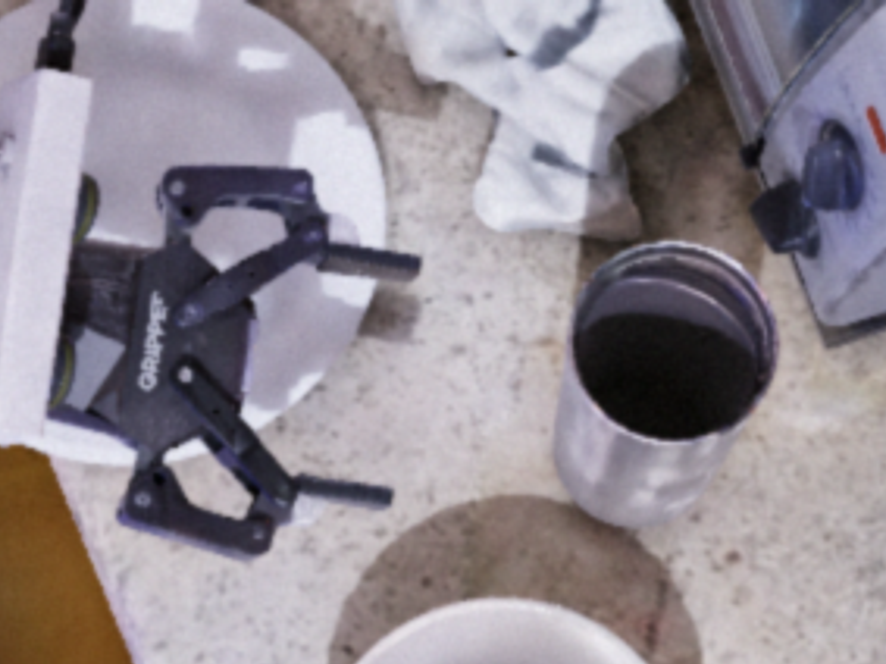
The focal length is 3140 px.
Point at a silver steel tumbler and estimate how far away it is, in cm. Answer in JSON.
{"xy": [665, 402], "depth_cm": 136.4}
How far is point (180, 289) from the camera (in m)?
1.210
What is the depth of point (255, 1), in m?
1.413
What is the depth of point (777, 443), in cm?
137.0
